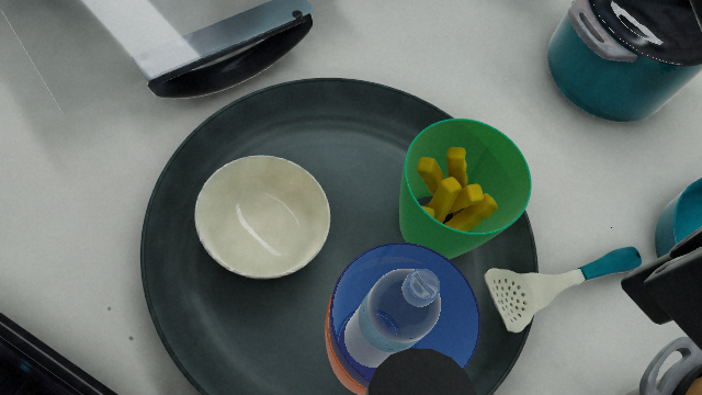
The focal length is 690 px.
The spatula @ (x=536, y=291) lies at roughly 433 millimetres from the camera.
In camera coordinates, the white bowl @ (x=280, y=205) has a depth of 458 millimetres.
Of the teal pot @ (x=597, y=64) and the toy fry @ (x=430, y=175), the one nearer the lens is the toy fry.
